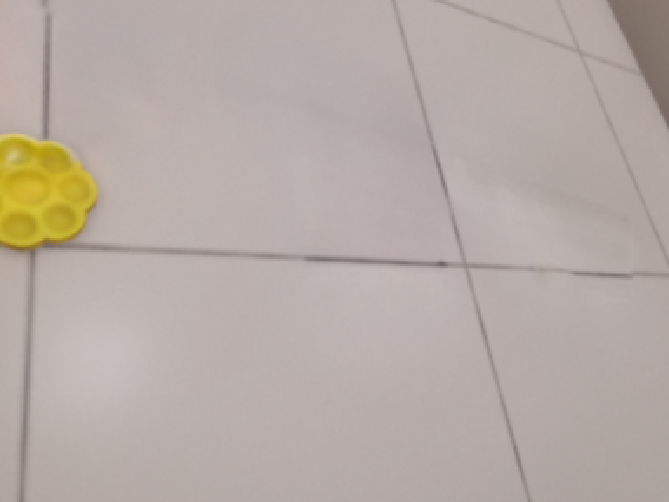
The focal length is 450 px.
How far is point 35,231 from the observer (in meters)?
0.288

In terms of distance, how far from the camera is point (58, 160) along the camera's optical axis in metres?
0.322

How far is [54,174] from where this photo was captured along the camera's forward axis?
0.311 m

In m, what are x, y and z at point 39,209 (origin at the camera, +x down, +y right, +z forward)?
(-0.028, -0.209, 0.295)

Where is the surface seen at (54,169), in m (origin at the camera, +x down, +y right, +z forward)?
(-0.060, -0.211, 0.318)

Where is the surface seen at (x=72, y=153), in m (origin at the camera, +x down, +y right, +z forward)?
(-0.072, -0.200, 0.324)

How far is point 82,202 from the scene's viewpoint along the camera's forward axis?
1.028ft

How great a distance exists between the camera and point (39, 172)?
0.305 metres

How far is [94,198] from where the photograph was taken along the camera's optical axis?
31.9 centimetres

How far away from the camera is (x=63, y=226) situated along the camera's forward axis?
304mm

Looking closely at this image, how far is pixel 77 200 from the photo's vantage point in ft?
1.036

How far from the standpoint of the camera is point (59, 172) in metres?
0.315
